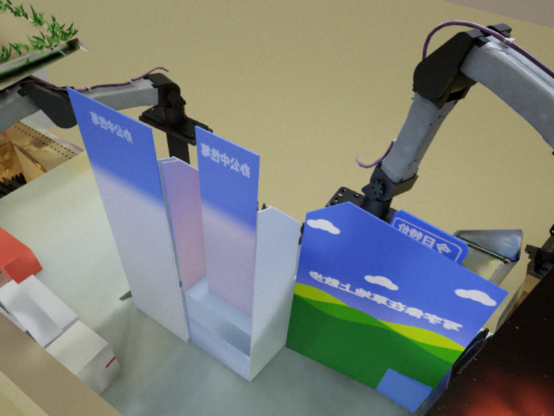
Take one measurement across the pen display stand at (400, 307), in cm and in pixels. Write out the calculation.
Real span ≈ 23.4 cm
Opposite edges: (300, 255), (469, 343)
Apparent span = √((469 − 300)² + (343 − 255)²) = 191 px
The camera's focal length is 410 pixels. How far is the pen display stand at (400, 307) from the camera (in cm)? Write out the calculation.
Depth = focal length × real span ÷ apparent span = 410 × 23.4 ÷ 191 = 50.2 cm
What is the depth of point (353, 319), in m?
0.575
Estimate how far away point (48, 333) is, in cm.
62.0
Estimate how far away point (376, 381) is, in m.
0.655
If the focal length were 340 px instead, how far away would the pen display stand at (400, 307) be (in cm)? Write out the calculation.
Depth = focal length × real span ÷ apparent span = 340 × 23.4 ÷ 191 = 41.7 cm
